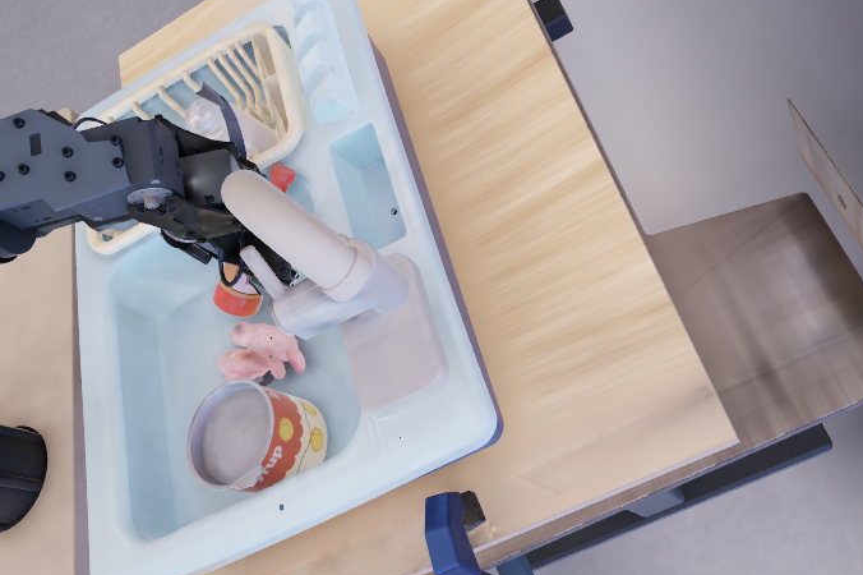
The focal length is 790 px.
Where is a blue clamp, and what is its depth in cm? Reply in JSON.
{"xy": [453, 551], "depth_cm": 43.2}
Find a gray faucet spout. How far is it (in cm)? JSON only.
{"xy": [263, 211], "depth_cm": 30.3}
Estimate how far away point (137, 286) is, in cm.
58.0
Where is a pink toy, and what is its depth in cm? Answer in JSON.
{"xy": [244, 363], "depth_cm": 53.6}
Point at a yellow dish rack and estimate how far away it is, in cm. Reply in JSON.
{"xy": [275, 79], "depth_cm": 57.0}
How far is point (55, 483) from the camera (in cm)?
66.4
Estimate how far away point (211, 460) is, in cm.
48.2
